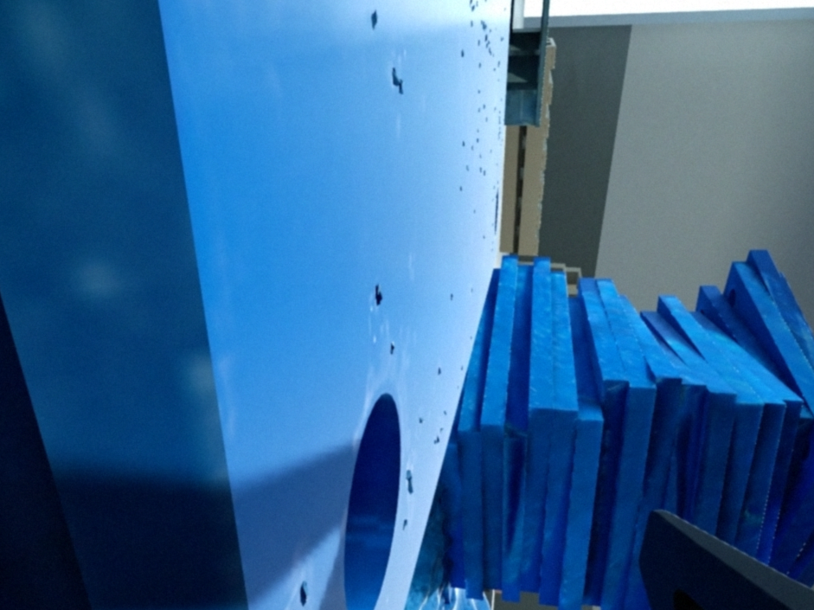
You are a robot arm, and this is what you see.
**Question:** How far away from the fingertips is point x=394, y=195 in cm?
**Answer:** 6.5 centimetres

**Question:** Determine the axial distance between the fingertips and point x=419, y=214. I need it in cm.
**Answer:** 3.2 centimetres

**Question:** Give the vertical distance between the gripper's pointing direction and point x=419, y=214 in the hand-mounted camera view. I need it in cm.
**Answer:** up: 5.6 centimetres

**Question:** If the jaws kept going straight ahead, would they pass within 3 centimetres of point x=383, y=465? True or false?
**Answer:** true

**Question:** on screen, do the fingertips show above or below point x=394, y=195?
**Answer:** below

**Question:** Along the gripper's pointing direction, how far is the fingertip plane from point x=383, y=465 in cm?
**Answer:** 0.9 centimetres

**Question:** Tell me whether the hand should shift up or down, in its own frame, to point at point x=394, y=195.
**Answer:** up

